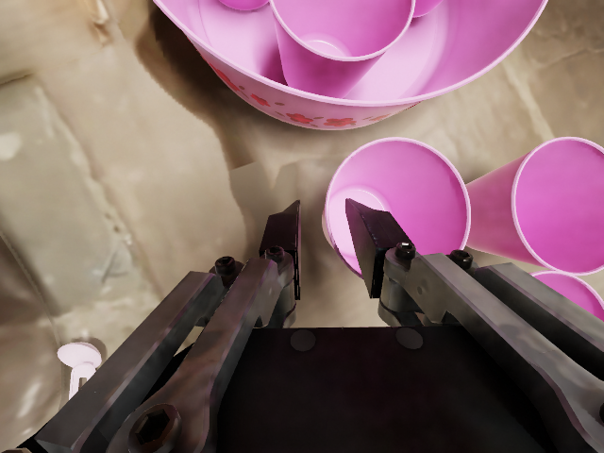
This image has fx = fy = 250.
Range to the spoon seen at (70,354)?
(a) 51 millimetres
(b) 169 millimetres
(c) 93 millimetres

b

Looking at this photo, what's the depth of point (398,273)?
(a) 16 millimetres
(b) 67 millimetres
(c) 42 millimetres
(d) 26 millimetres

b

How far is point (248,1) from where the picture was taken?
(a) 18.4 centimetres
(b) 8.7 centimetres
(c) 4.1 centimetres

a

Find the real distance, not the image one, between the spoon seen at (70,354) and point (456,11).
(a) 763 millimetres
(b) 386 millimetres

b

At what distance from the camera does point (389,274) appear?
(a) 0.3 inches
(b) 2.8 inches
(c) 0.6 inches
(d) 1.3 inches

b

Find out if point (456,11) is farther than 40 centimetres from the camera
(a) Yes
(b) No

b

